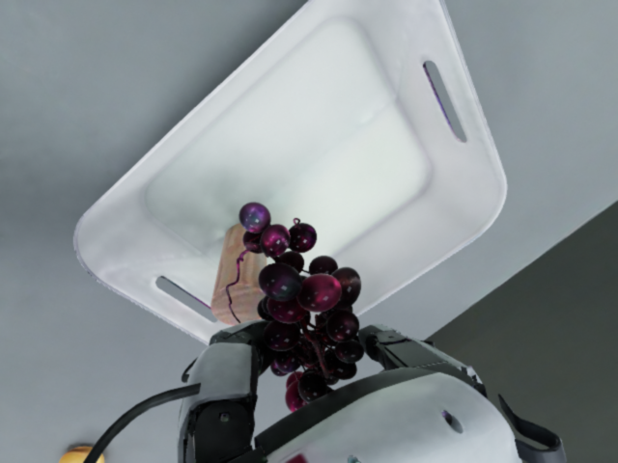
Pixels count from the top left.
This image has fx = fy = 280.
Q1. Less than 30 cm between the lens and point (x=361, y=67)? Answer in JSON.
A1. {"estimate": true}

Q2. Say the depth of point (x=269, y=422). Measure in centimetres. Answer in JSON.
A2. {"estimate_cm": 50.6}

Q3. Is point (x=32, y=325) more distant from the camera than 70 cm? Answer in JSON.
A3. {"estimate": false}

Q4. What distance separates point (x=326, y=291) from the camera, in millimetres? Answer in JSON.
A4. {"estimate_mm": 134}

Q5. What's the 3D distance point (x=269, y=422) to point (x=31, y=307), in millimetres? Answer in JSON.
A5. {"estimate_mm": 410}

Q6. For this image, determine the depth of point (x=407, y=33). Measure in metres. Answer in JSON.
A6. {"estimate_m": 0.189}

